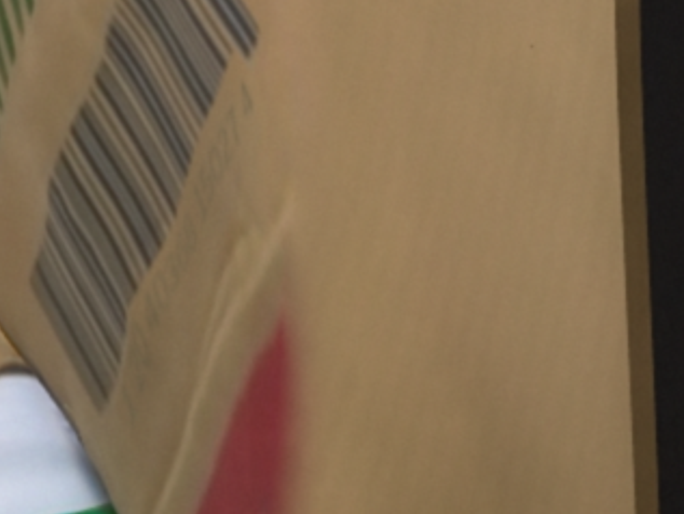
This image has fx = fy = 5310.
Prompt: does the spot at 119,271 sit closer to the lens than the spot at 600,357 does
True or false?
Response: false

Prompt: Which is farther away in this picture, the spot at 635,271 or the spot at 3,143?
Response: the spot at 3,143

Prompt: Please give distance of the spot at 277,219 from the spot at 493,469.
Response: Roughly 81 mm in a straight line.

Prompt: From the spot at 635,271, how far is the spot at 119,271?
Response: About 217 mm, straight-line.

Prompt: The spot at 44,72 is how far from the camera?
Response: Its depth is about 1036 mm.

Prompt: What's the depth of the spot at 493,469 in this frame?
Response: About 912 mm from the camera.

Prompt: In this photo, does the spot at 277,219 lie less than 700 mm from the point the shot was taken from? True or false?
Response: false

